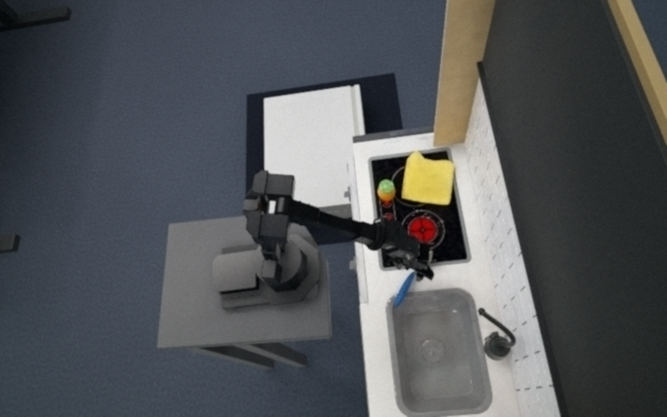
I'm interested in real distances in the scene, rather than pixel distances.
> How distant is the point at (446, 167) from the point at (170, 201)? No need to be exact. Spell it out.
five feet
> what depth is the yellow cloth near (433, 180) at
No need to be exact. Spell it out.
four feet
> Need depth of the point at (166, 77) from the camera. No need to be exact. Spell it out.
eight feet
